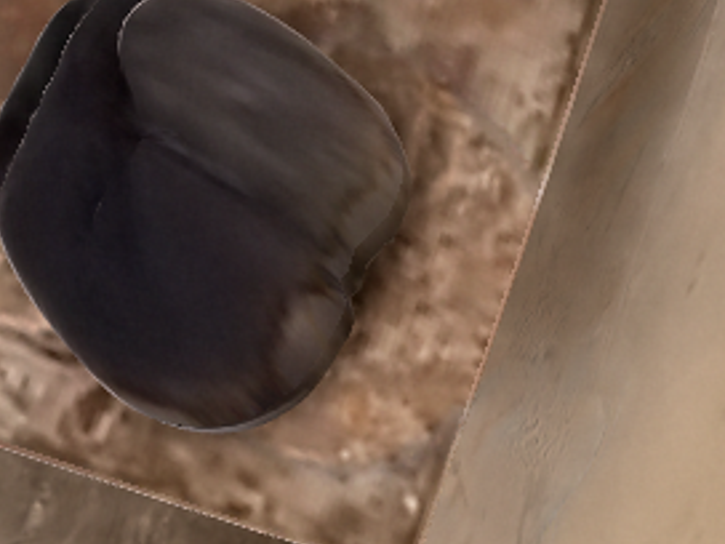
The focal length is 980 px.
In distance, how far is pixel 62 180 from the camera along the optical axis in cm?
18.5

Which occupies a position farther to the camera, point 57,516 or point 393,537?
point 57,516

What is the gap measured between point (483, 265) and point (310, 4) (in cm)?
6.9

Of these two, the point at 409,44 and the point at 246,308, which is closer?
the point at 246,308

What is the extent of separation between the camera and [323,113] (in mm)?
193

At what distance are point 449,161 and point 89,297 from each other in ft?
0.275

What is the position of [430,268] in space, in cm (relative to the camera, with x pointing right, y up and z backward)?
(1.5, 0.1, -22.0)

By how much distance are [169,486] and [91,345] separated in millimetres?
36

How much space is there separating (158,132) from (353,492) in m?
0.085

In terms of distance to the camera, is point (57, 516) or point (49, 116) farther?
point (57, 516)

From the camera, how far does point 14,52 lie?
0.216 metres

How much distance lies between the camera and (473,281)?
0.221m

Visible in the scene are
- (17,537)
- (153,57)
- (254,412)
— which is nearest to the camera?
(153,57)

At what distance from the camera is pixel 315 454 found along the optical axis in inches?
8.39

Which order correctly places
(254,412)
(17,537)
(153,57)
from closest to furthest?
(153,57) < (254,412) < (17,537)

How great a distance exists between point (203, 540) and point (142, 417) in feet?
2.225

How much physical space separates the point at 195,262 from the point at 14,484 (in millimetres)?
725

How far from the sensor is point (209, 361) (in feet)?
0.642

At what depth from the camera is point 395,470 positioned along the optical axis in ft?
0.704

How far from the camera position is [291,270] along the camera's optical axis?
197 mm

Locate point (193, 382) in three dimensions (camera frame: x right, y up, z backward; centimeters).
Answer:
(-3.3, -2.2, -19.7)

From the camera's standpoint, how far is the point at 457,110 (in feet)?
0.737

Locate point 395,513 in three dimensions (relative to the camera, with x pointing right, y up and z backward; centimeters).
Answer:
(0.7, -5.3, -21.4)
